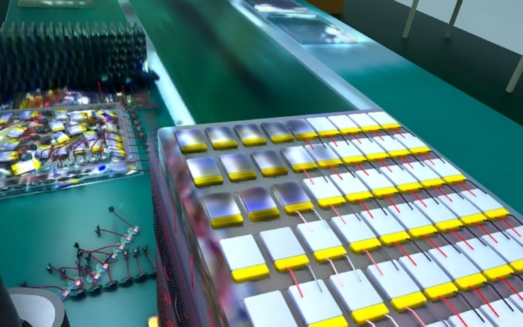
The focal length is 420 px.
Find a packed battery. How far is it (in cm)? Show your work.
Pixel: (220, 133)
Opposite edges: (207, 139), (234, 136)
Apparent span = √((234 - 207)² + (139 - 136)²) = 27 px
True span ≈ 2.1 cm
Depth = focal length · true span / apparent span = 420 · 2.1 / 27 = 32.7 cm
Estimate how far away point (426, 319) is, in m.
0.210
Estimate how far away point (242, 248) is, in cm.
22.9
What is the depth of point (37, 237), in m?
0.555
